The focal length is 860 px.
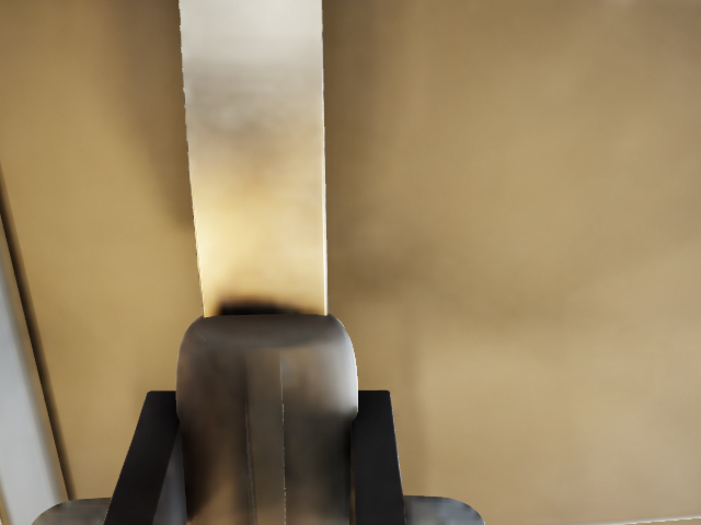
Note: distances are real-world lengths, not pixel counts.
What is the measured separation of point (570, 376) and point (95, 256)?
0.108 m

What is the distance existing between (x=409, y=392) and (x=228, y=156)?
8.9cm

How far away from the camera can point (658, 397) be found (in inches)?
7.88

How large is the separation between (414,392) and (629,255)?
56 millimetres

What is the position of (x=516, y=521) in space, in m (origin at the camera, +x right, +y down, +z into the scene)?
(0.042, 0.065, 0.217)

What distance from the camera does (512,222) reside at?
178mm

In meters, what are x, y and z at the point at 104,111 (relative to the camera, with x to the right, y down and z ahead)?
(-0.047, -0.029, 0.163)

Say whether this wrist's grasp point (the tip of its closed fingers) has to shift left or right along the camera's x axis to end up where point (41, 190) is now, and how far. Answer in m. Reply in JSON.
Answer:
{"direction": "left", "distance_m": 0.048}

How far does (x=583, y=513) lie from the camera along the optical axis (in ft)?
0.710

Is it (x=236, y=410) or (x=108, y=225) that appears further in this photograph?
(x=108, y=225)

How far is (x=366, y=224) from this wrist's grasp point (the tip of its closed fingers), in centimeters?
4.7

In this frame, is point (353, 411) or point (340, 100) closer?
point (353, 411)

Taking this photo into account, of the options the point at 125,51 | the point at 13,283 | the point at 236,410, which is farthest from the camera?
the point at 13,283

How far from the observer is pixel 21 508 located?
199 mm

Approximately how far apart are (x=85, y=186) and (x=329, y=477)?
0.076 meters

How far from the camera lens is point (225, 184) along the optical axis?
12.9 centimetres

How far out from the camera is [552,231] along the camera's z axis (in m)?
0.179

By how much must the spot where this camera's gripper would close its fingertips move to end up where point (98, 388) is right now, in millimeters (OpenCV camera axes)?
(-43, -3, 36)

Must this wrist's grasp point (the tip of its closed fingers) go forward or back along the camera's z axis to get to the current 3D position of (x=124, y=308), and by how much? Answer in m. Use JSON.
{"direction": "forward", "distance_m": 0.027}

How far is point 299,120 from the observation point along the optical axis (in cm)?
12.6

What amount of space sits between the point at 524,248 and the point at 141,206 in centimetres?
8.0

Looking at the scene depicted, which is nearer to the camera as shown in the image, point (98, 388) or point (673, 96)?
point (673, 96)

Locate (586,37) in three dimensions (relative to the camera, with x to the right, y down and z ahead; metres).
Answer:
(0.044, -0.042, 0.160)

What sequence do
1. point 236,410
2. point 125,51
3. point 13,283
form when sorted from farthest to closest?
point 13,283 > point 125,51 > point 236,410

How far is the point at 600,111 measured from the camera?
0.167 meters

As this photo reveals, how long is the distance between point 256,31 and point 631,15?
2.97 inches

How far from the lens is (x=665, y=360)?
19.5 centimetres
